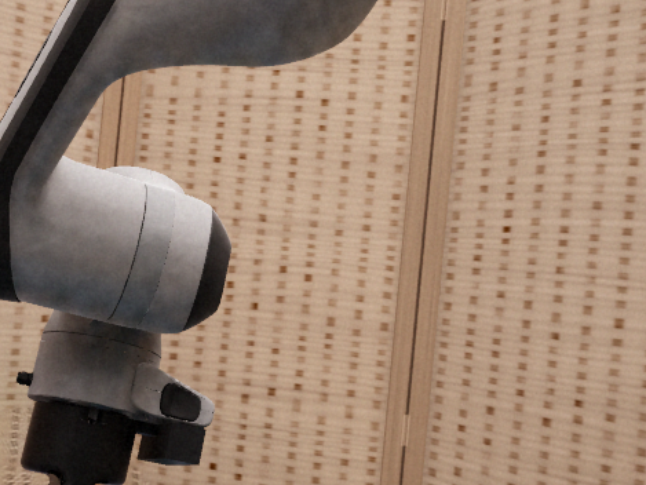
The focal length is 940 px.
### Camera-to-spot at pixel (102, 104) range? (Unit: m) Roughly is fine. Just the number.
1.4

### From where this photo was taken, how far away is the spot at pixel (277, 75)? (Unit: m) Roughly is fine. Just the number.
1.4

### Distance between the spot at pixel (354, 203) and the spot at pixel (530, 141) please
(Unit: m) Roughly is fine. Just the number.
0.3

### Depth reading at the spot at pixel (354, 203)? (Unit: m) Roughly is fine. Just the number.
1.4

